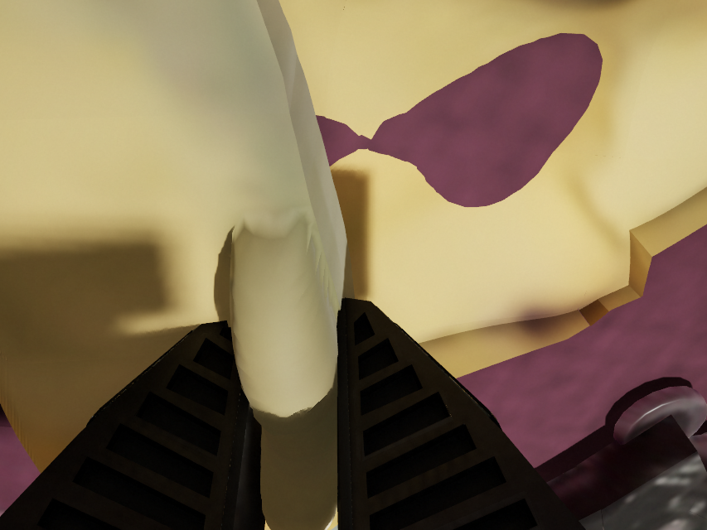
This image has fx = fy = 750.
For this photo, is point (321, 144) or point (512, 402) closer to the camera?
Point (321, 144).

what is distance between point (562, 523) and point (321, 144)
A rough figure will do.
2 inches.

Depth check: which is nearer the camera, point (562, 523) or point (368, 33)?
Point (562, 523).

Not the pixel distance, the real one: how far is point (549, 420) from point (368, 33)? A rough figure will do.
4 inches.

What's the camera depth reading for point (263, 489)? A rough figure will do.
4 inches.

Would you say point (55, 521) sits under 1.2 inches away from the camera? Reply YES or NO.
NO.

